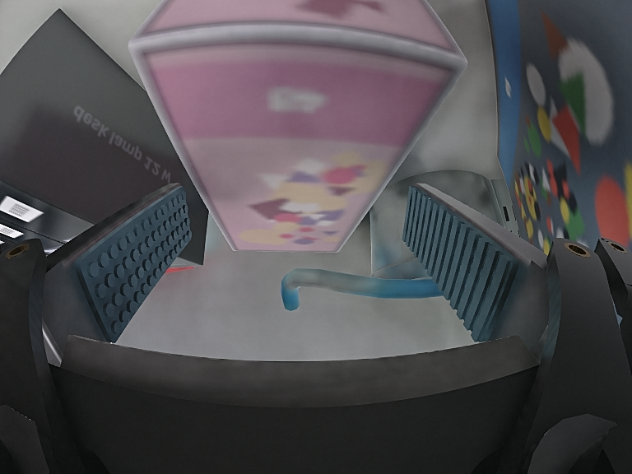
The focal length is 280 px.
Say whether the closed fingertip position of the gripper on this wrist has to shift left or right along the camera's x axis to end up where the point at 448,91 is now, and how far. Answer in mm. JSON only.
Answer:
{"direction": "right", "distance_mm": 41}

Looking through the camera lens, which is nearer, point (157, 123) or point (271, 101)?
point (271, 101)

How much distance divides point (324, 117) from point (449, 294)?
0.06 meters

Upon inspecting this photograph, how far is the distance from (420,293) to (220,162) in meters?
0.21

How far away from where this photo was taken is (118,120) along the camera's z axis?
0.418 ft

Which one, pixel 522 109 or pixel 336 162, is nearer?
pixel 336 162

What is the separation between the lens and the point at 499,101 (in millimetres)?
153

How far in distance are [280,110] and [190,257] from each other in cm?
15.7

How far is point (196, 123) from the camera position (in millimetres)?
68

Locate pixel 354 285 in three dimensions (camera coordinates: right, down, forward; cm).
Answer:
(3.3, 4.1, 23.5)

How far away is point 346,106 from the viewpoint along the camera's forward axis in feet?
0.21

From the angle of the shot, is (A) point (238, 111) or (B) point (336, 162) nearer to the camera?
(A) point (238, 111)

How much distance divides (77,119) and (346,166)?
142mm

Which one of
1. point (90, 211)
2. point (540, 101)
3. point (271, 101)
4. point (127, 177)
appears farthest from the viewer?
point (127, 177)

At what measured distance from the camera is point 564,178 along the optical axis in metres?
0.08

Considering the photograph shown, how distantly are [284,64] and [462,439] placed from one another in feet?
0.22

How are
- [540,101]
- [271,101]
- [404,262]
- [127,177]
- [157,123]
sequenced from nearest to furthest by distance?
[271,101] < [540,101] < [127,177] < [157,123] < [404,262]

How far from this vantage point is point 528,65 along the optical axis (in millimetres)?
80

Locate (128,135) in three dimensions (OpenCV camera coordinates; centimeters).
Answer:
(-11.6, -6.3, 13.7)

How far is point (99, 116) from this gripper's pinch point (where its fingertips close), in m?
0.13

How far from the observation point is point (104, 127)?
0.12 metres

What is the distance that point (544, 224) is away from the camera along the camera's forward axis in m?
0.12

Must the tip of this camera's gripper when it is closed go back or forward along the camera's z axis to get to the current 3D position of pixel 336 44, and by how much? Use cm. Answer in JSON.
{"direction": "back", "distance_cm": 6.5}

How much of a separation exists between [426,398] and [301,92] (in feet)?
0.21

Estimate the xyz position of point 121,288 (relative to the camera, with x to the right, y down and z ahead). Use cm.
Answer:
(-4.7, 1.2, 5.4)

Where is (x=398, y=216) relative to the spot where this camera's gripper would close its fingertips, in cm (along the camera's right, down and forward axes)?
(9.2, -0.6, 16.4)

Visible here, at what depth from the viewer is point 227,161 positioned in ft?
0.29
